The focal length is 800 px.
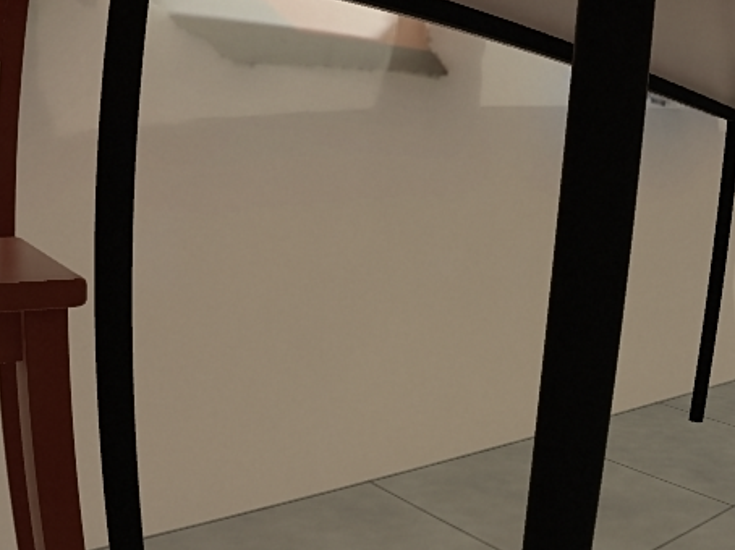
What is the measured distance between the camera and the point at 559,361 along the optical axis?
1.228 feet

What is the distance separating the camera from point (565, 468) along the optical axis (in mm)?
376

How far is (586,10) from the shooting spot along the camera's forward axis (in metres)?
0.356

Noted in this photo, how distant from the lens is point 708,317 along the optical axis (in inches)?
71.40

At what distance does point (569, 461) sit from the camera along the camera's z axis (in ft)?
1.232

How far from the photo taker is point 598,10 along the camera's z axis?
1.149 feet

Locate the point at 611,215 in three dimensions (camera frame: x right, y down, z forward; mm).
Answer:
(112, -29, 358)

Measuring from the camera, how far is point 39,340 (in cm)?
60.4

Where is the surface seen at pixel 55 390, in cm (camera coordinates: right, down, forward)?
(-25.7, 8.7, 61.8)

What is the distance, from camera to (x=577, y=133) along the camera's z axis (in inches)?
14.28

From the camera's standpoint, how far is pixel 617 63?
349 mm
